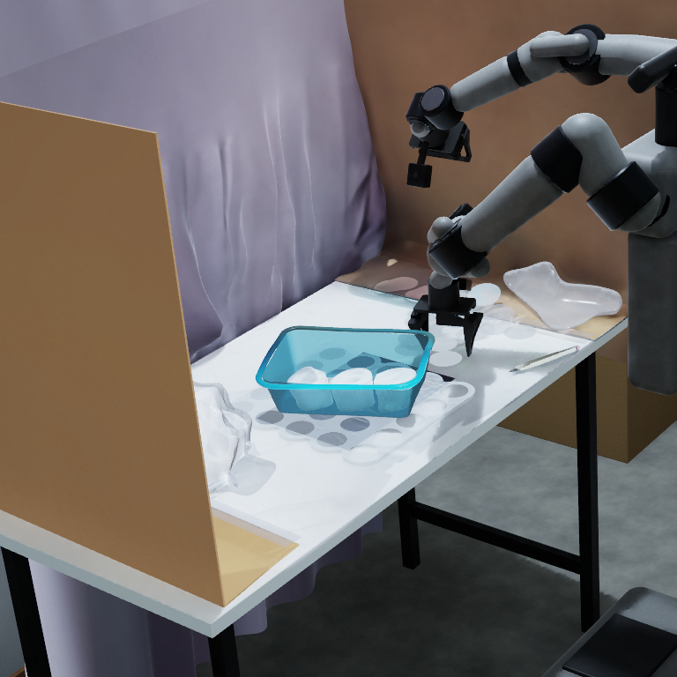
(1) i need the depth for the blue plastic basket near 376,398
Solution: Roughly 2.76 meters.
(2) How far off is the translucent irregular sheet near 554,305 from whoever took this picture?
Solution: Roughly 3.09 meters.
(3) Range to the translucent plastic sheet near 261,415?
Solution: Roughly 2.84 meters.
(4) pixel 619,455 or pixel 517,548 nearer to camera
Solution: Pixel 517,548.
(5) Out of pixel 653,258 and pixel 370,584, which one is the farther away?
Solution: Pixel 370,584.
